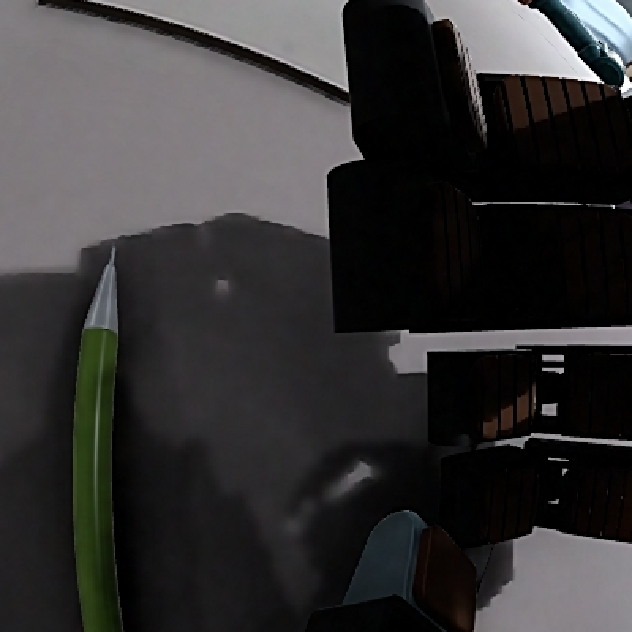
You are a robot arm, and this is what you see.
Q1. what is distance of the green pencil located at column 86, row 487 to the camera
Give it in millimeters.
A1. That's 63 mm.

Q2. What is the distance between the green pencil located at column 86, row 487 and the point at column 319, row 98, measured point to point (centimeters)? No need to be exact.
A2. About 13 cm apart.

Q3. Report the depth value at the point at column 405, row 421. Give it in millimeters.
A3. Looks like 104 mm.

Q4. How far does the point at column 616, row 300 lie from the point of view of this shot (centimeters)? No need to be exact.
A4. Approximately 6 cm.

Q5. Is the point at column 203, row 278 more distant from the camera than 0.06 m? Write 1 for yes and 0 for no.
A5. 1

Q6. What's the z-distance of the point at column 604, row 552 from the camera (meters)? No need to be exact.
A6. 0.12 m, roughly.

